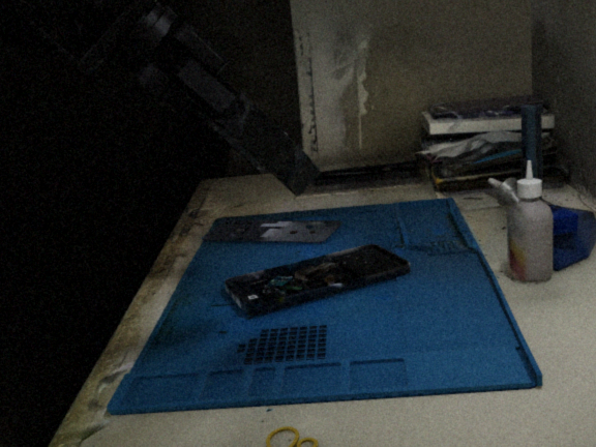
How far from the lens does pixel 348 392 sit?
1.590 ft

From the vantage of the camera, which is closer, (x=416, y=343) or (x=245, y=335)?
(x=416, y=343)

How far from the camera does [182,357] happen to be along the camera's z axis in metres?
0.57

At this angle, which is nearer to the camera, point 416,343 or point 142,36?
point 142,36

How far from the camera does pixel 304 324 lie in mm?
599

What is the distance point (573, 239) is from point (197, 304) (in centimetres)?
34.6

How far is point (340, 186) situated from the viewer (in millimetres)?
980

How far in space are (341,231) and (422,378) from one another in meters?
0.34

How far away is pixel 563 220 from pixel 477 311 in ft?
0.41

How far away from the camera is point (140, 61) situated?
1.682 ft

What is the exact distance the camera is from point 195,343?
589 mm

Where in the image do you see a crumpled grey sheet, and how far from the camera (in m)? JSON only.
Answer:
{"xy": [460, 150], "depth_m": 0.902}

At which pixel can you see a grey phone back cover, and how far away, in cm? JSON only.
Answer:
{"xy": [261, 232], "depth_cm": 83.5}

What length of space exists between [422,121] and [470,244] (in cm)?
32.8

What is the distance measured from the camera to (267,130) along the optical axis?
0.50 meters

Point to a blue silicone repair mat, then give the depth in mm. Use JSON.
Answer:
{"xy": [472, 347], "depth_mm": 527}

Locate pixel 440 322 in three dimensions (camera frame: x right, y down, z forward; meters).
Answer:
(0.111, 0.077, 0.571)

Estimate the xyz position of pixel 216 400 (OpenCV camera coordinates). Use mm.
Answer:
(-55, 119, 493)

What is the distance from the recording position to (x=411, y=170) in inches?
38.33

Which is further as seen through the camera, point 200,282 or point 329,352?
point 200,282
